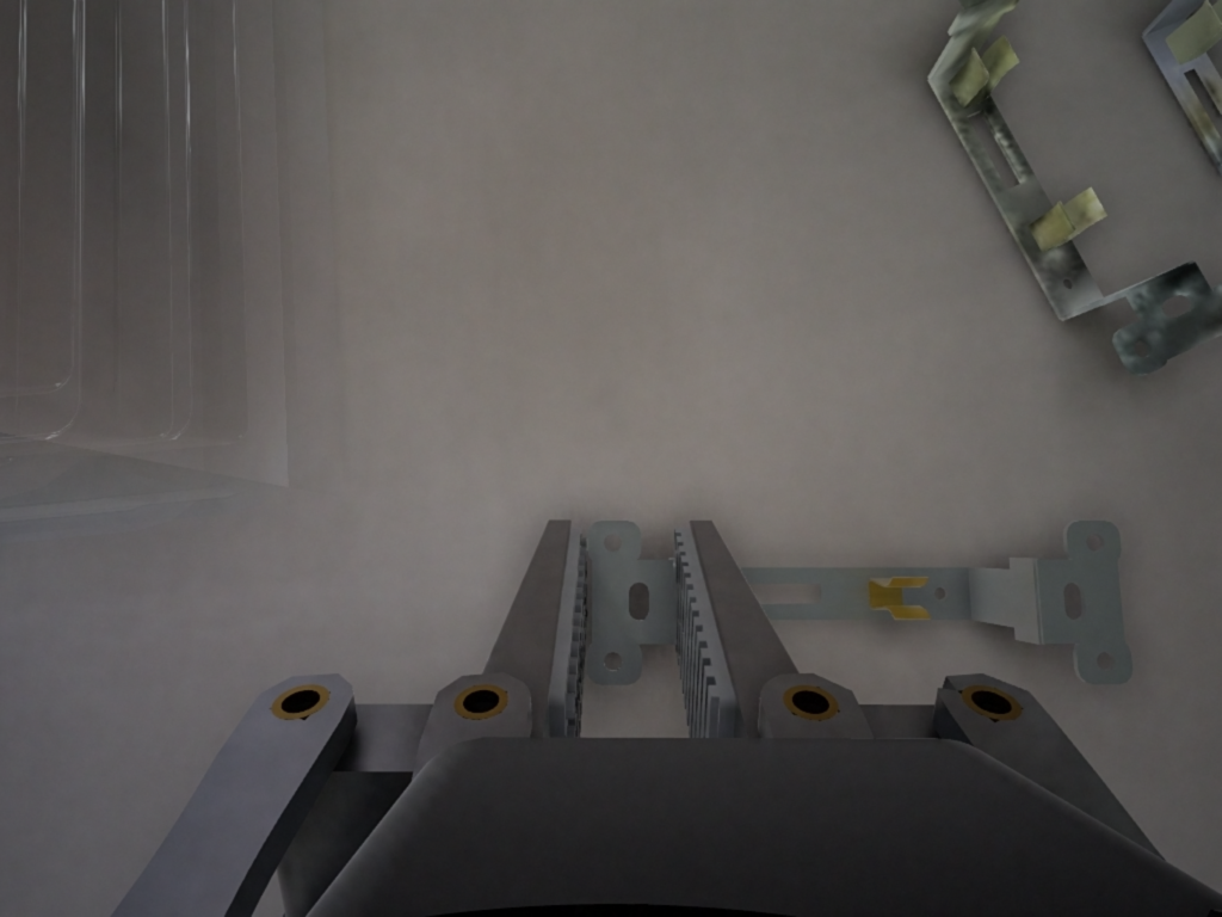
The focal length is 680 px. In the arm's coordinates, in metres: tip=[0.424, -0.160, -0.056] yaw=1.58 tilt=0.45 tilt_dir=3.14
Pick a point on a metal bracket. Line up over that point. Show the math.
Metal bracket: pixel (1187, 39)
Going straight down, the gripper lands at: (628, 577)
Error right in the image ≈ 0.133 m
Error up in the image ≈ 0.127 m
Image right, in the arm's axes = (cos(yaw), sin(yaw)) = (cos(1.58), sin(1.58)) = (-0.009, 1.000)
Image up, in the arm's axes = (-sin(yaw), cos(yaw)) = (-1.000, -0.009)
Move = error right × image right + error up × image up = 0.133 × (-0.009, 1.000) + 0.127 × (-1.000, -0.009) = (-0.128, 0.132) m
Target = tip + move = (0.424, -0.160) + (-0.128, 0.132) = (0.296, -0.028) m
Length of the move = √((-0.128)² + 0.132²) = 0.184 m
Lined up to begin with (within 0.02 m)? 0.184 ≥ 0.02, so no
